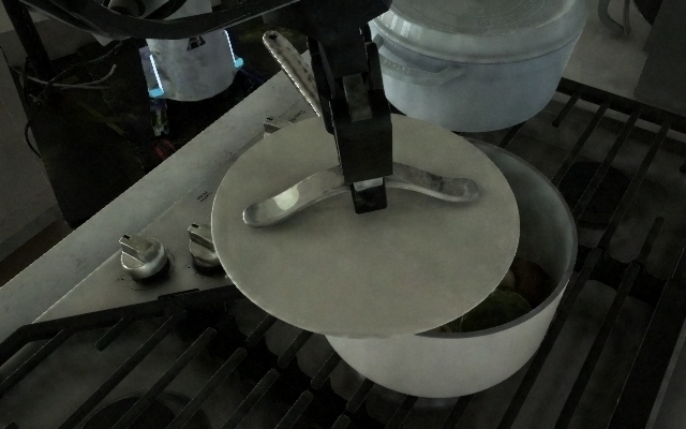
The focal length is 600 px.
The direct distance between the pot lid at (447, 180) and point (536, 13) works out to 0.319 m.
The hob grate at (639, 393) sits 0.464 m from the camera.
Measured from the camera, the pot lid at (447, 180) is 0.400 m away.
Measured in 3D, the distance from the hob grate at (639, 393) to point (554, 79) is 0.340 m.
